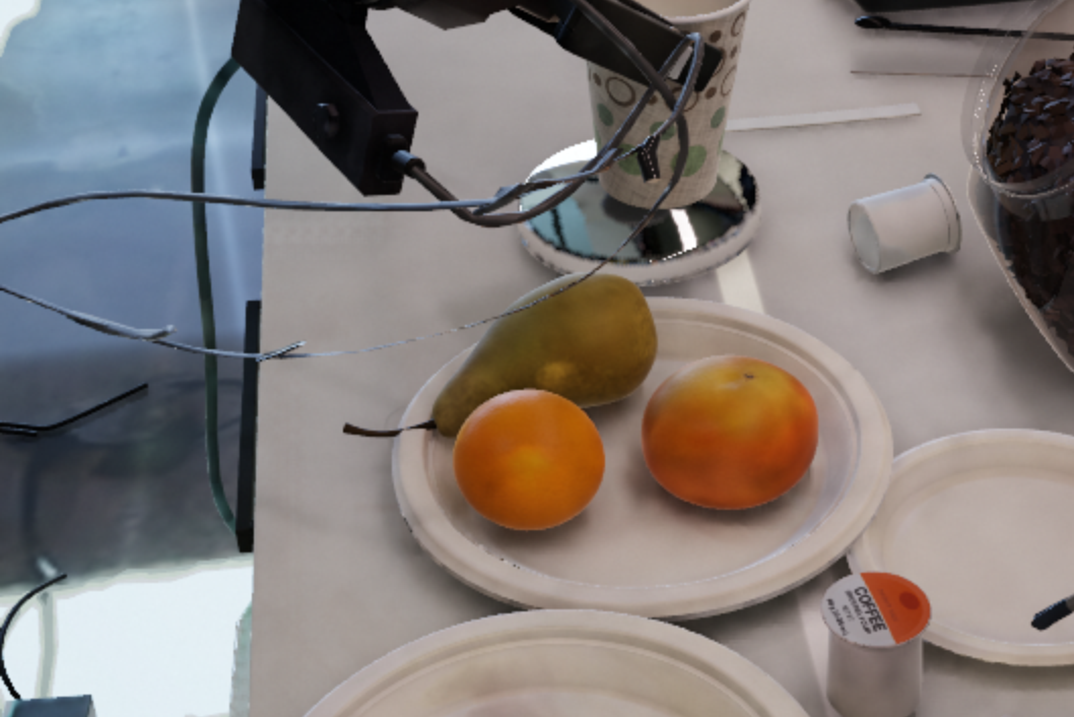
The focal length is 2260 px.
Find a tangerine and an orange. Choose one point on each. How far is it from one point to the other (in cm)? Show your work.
Tangerine: at (551, 449), depth: about 95.8 cm
Orange: at (727, 433), depth: about 96.6 cm
Offset across the image: about 7.5 cm
Depth offset = 96.6 - 95.8 = 0.8 cm
Total distance = sqrt(offset across the image^2 + depth offset^2) = sqrt(7.5^2 + 0.8^2) = 7.5 cm
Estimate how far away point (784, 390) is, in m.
0.984
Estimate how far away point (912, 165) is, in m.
1.235
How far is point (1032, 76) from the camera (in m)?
1.080
